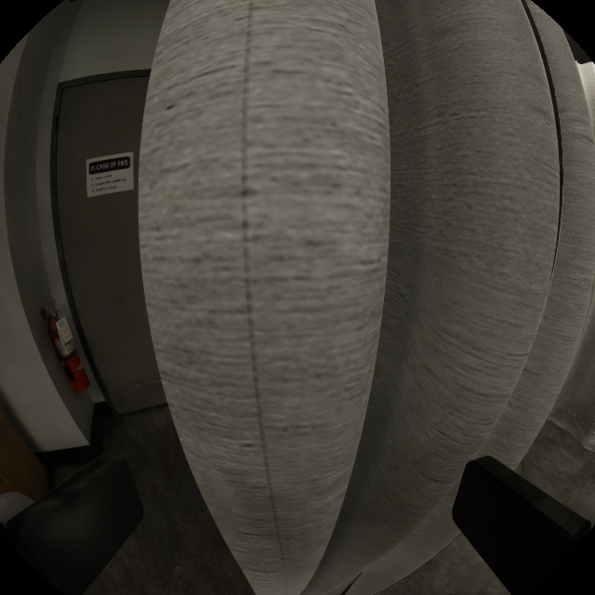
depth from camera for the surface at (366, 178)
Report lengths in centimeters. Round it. 6 centimeters.
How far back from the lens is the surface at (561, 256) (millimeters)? 127 millimeters.
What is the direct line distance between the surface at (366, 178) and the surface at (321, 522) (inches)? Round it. 6 inches.
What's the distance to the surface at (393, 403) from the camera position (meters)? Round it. 0.16 meters.
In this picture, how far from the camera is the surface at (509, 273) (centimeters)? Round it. 9 centimeters.
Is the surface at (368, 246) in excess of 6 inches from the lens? No.
